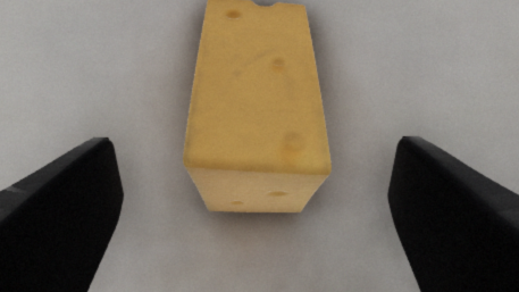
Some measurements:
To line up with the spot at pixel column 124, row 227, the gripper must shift left.
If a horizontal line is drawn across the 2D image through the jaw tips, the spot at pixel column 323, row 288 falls below it.
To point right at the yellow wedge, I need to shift 0 centimetres right and 2 centimetres up.
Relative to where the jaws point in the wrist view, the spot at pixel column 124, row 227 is 4 centimetres down.
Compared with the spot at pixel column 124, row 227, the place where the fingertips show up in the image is higher.
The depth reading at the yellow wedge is 10 centimetres.
